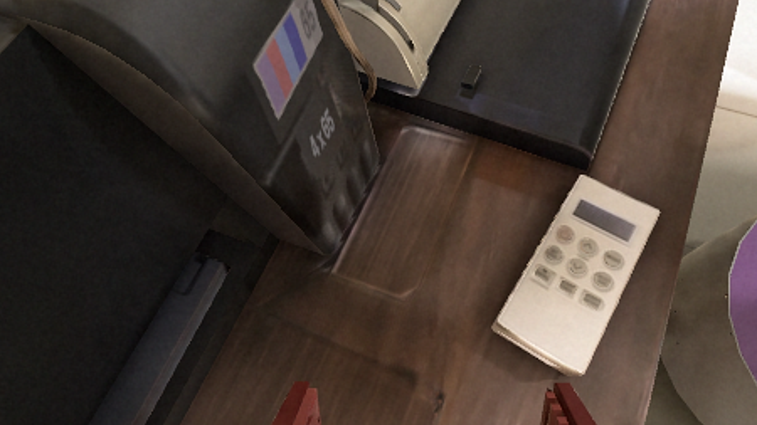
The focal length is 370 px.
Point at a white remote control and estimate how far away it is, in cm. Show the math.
Position in the image: (586, 246)
Opposite edges: (535, 253), (620, 296)
Size in the image = sqrt((620 - 535)^2 + (296 - 253)^2) = 95 px
True size ≈ 5.1 cm
Distance = focal length * true size / size in the image = 370 * 5.1 / 95 = 19.9 cm
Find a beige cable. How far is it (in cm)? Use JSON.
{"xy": [362, 61], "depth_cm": 16.7}
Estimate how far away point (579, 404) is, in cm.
8.7
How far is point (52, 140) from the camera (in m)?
0.113
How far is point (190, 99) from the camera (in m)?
0.108
